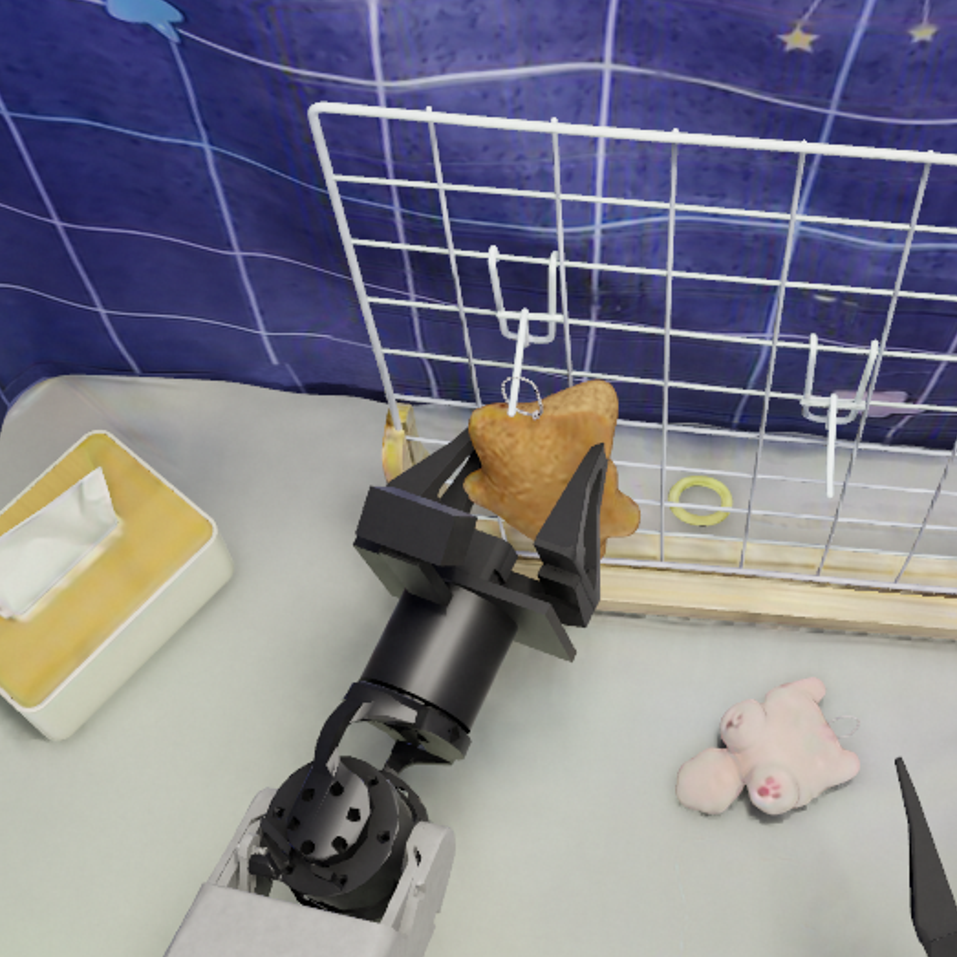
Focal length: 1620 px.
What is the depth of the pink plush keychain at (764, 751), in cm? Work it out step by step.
True span ≈ 7.0 cm
Endpoints: (744, 700), (789, 810)
Span in the image = √((789 − 744)² + (810 − 700)²) = 119 px
Distance = focal length × true span / span in the image = 1620 × 7.0 / 119 = 95.3 cm
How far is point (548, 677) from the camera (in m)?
1.040
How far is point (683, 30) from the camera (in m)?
0.711
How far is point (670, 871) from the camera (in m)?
0.982
